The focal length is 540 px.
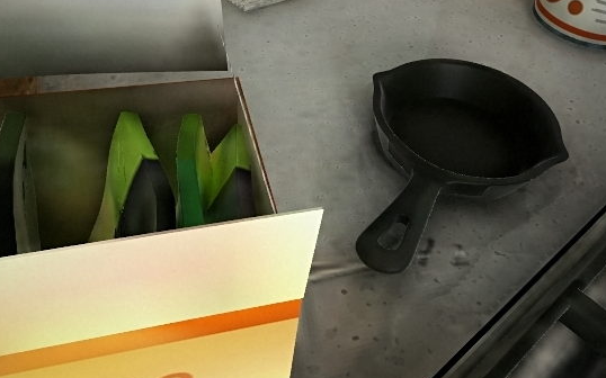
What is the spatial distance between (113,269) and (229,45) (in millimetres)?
282

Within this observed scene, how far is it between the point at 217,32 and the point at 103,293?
0.081 metres

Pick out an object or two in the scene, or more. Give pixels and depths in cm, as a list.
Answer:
- tea sachet (8,171): 11.4 cm
- small black pan (434,111): 29.6 cm

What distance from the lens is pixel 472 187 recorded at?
0.234 m

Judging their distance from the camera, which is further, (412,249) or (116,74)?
(116,74)

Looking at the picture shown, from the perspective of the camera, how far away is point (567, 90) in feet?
1.070

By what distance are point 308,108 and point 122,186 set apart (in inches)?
6.73

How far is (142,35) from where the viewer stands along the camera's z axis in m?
0.129

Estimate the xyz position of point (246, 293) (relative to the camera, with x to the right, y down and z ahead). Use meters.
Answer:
(-0.009, 0.016, 0.084)

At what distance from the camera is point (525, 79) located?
330 millimetres

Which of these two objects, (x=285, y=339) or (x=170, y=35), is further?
(x=170, y=35)

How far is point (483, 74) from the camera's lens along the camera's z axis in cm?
29.4

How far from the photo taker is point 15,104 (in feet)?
0.423

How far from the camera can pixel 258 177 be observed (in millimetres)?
126

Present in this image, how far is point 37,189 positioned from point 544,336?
0.586 ft

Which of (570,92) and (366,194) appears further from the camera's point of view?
(570,92)

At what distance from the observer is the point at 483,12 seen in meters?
0.380

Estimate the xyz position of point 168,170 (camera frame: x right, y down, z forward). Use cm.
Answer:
(-3.9, -0.5, 15.7)
